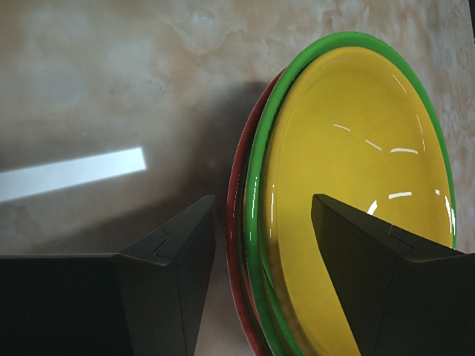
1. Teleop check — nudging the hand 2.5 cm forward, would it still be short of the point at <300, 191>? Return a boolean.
true
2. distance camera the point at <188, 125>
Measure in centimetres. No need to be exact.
15 cm
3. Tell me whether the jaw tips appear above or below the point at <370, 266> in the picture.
above
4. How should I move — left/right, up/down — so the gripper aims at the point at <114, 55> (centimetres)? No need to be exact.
left: 7 cm; up: 5 cm
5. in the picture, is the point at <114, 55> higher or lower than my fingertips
higher
